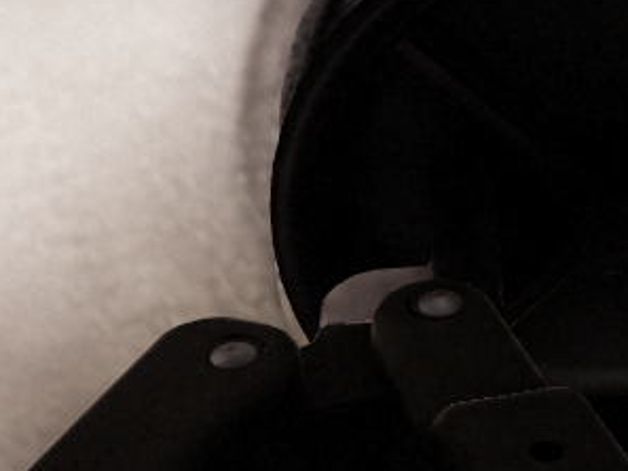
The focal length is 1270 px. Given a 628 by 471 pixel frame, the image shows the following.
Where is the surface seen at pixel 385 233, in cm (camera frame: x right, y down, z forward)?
(1.0, 0.0, 17.2)

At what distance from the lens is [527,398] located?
0.317ft

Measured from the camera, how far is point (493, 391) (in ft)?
0.343

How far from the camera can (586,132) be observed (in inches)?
6.43

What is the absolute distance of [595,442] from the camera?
0.298 ft

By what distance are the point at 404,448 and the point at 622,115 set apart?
6.5 centimetres

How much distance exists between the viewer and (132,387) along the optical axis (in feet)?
0.359

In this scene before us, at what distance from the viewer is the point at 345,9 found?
17.6 cm

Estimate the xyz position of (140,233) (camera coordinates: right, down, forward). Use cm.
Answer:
(-2.5, 0.0, 18.9)

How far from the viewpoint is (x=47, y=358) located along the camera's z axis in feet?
0.652

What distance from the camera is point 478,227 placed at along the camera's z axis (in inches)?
5.51

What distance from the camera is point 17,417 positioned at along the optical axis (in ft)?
0.667

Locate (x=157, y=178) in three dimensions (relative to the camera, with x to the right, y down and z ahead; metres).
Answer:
(-0.023, -0.008, 0.185)

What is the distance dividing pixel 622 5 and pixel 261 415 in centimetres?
7.7

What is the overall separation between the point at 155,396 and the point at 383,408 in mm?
21
